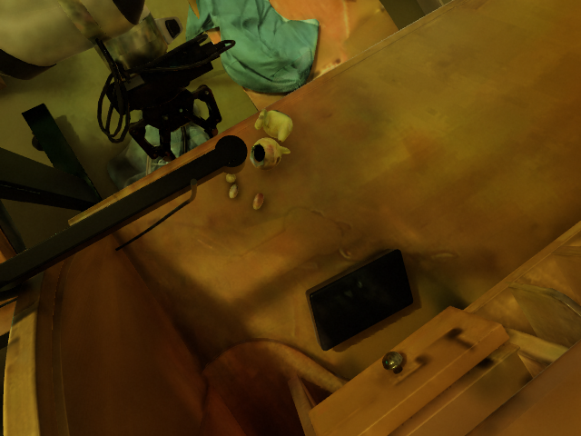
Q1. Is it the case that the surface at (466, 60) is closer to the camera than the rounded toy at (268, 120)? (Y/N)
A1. N

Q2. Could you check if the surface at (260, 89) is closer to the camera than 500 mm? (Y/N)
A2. N

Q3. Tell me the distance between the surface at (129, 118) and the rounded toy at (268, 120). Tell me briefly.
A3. I get 173 mm.

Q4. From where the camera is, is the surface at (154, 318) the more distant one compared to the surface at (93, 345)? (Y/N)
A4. Y

